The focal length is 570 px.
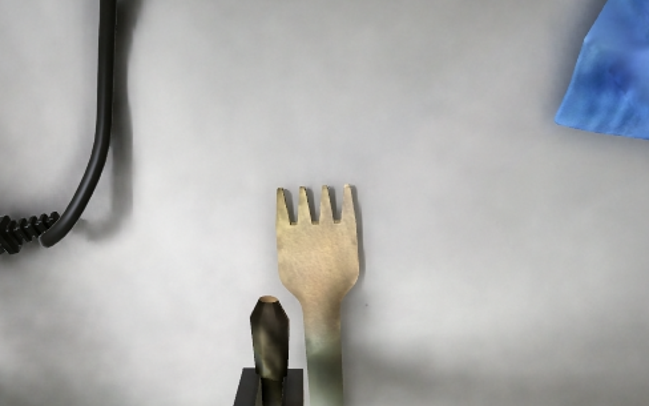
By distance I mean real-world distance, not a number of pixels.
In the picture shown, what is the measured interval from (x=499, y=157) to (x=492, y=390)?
0.107 meters

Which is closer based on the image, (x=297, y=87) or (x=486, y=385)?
(x=297, y=87)

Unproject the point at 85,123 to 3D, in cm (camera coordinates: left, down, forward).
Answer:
(7.8, -2.6, 18.3)

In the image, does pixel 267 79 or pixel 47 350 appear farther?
pixel 47 350

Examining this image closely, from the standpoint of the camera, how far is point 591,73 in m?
0.171

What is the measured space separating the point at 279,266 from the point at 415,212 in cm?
5.2

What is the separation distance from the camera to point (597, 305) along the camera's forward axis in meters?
0.222

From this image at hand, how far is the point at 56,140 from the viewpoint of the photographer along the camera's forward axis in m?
0.186

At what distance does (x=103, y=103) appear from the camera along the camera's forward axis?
0.174 meters

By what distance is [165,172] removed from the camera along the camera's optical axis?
192 millimetres

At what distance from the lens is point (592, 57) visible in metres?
0.168

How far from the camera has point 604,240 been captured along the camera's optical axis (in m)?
0.207

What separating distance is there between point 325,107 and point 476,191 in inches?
2.36

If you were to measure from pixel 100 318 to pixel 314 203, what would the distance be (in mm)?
99

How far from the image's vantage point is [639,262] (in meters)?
0.212

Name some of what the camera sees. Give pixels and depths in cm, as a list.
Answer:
- wooden fork (321, 286): 21.3 cm

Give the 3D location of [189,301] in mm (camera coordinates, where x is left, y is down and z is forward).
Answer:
(52, 37, 220)

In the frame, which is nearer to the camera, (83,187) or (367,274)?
(83,187)
